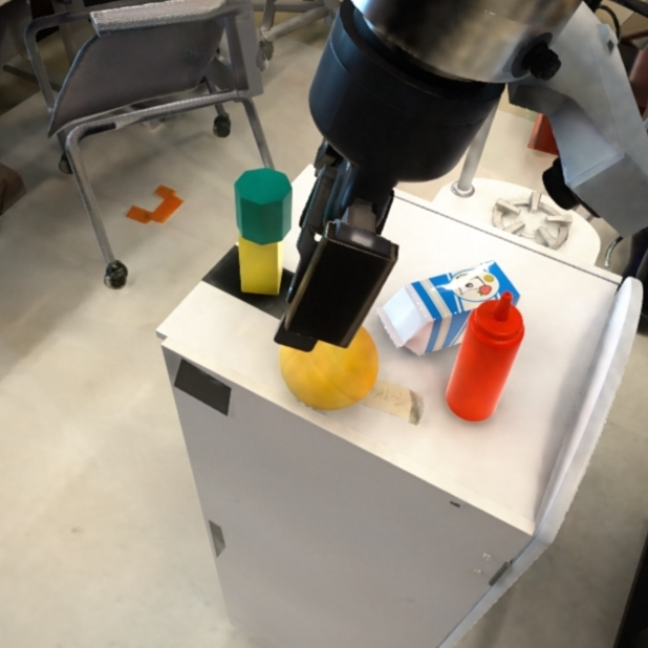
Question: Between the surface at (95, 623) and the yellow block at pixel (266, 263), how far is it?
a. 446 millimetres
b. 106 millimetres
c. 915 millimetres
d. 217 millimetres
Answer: c

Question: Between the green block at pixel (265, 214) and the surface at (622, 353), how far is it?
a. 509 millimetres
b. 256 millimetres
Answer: b

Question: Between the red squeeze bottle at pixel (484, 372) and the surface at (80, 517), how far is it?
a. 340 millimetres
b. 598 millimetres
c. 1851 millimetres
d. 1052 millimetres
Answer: d

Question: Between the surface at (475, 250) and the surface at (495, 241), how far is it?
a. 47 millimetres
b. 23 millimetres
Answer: b

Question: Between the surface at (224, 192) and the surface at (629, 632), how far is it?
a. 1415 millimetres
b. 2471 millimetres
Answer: a

